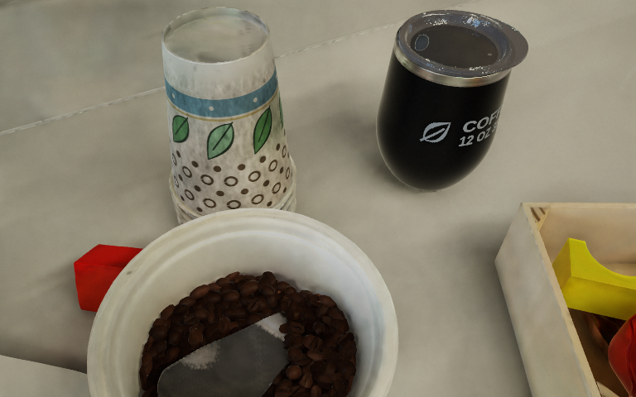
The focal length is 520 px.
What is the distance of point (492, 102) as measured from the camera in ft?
1.121

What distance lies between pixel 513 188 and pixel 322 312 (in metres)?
0.204

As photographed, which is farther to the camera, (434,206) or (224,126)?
(434,206)

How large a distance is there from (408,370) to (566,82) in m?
0.356

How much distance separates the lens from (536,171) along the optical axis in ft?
1.417

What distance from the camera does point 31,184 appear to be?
40.7cm

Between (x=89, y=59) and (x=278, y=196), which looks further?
(x=89, y=59)

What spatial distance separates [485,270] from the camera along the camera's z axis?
364 mm

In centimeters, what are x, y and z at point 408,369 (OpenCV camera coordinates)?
(5.5, 10.3, 31.4)

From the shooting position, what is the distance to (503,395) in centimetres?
30.5

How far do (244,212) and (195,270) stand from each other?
0.047 m

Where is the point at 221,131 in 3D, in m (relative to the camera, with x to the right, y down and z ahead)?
(-0.055, -0.039, 0.300)

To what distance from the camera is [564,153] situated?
0.448 m

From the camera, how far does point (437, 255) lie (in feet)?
1.219

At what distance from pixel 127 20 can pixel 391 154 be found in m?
0.248

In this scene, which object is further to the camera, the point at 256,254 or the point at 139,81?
the point at 139,81

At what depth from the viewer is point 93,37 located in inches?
16.98
